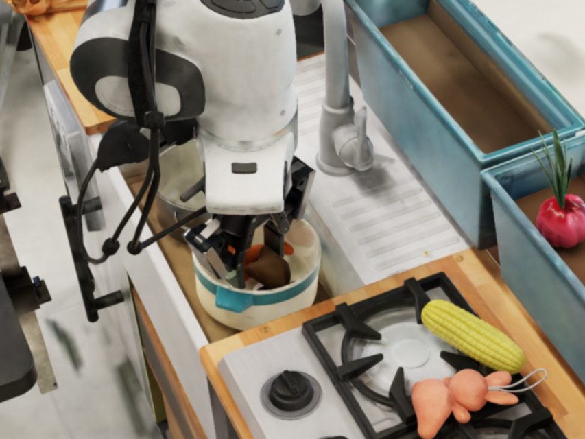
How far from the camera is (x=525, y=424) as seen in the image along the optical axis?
103.5 cm

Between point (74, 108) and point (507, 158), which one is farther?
point (74, 108)

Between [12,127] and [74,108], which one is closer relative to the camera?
[74,108]

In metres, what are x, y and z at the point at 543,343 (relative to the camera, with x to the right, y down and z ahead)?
(0.214, 0.106, 1.137)

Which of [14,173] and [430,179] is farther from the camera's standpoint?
[14,173]

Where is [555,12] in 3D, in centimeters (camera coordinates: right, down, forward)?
(47.8, -37.8, 242.5)

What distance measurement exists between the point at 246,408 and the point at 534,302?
0.249 m

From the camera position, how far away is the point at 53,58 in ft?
4.773

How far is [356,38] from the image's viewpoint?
1246 mm

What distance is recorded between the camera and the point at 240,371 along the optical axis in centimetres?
111.2

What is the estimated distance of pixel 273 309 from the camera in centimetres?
125.4

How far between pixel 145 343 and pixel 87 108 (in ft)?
1.031

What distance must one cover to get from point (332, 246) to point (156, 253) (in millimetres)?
167

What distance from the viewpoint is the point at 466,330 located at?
42.20 inches

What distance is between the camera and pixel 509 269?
43.09 inches

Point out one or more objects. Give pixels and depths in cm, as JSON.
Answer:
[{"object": "yellow corn plushy", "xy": [489, 354], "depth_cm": 106.7}, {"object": "pink orange plushy", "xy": [445, 397], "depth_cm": 103.4}, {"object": "gray faucet spout", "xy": [341, 80], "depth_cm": 123.0}, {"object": "red radish", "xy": [566, 210], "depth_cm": 100.7}, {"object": "faucet handle", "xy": [352, 140], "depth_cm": 124.2}]

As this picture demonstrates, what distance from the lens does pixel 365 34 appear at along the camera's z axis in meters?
1.213

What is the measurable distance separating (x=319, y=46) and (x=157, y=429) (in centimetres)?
63.4
